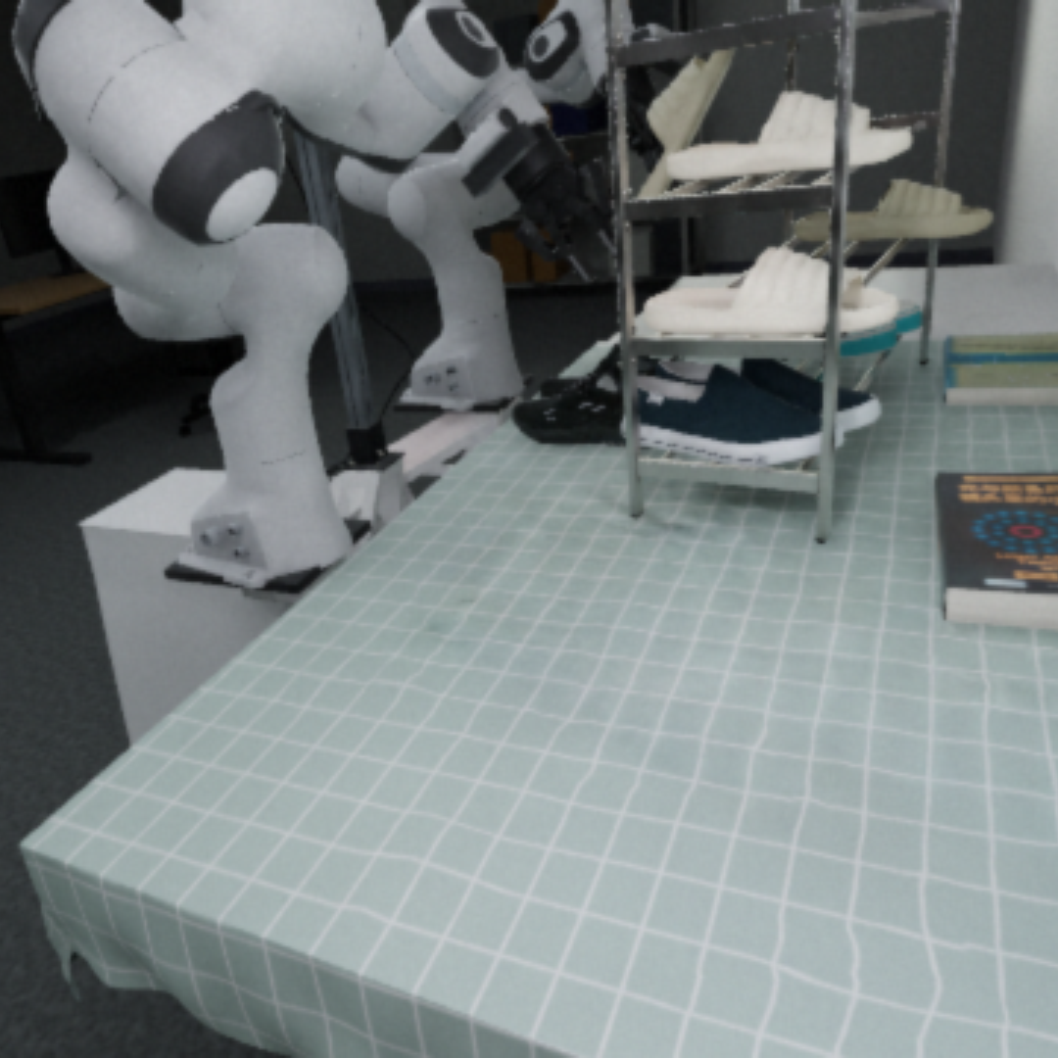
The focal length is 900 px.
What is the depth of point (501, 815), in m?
0.679
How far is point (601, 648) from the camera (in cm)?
85.6
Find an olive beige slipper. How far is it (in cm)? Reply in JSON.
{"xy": [897, 218], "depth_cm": 127.2}
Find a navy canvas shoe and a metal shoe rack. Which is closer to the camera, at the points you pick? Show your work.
Navy canvas shoe: pixel (736, 409), depth ≈ 100.7 cm
Metal shoe rack: pixel (680, 207), depth ≈ 90.9 cm
Depths: 90.9 < 100.7
Closer to the camera: metal shoe rack
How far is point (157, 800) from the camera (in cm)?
75.1
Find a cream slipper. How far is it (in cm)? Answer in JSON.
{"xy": [777, 145], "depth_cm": 97.3}
